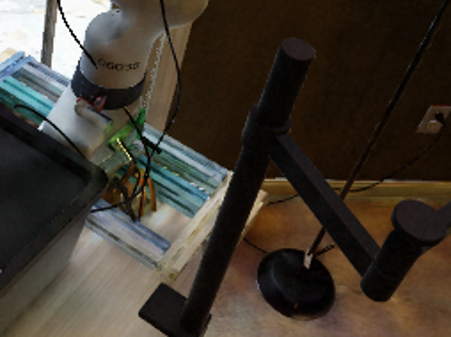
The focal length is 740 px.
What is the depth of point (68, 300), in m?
1.120
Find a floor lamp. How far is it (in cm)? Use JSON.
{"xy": [295, 284], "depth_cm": 203.4}
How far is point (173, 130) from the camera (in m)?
2.094
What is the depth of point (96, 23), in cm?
118.1
